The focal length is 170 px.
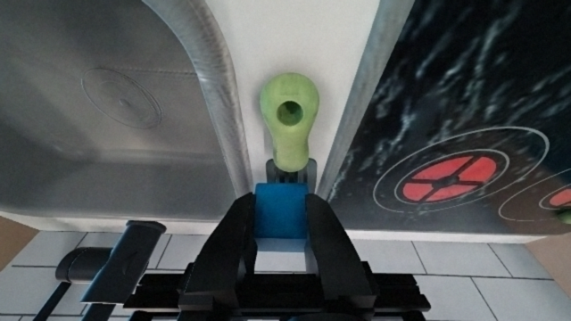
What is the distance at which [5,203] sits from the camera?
15.1 cm

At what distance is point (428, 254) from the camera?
0.204m

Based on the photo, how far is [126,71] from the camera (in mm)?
132

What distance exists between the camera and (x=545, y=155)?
9.5 centimetres

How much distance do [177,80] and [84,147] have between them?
15.9 centimetres

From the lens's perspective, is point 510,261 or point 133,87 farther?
point 510,261

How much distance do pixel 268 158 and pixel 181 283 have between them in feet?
0.226

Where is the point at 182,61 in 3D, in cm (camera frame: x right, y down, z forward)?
(-7.6, -7.3, 12.6)

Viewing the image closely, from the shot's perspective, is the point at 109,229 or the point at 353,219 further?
the point at 109,229

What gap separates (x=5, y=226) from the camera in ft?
0.578

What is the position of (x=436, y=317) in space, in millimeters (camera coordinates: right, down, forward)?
(147, 154, 166)

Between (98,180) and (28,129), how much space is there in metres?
0.077

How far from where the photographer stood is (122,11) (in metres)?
0.105

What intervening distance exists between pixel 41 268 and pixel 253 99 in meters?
0.296

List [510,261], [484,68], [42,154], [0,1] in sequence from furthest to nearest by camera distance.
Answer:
1. [510,261]
2. [42,154]
3. [0,1]
4. [484,68]

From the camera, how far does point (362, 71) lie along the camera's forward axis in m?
0.065

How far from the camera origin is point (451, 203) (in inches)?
5.35
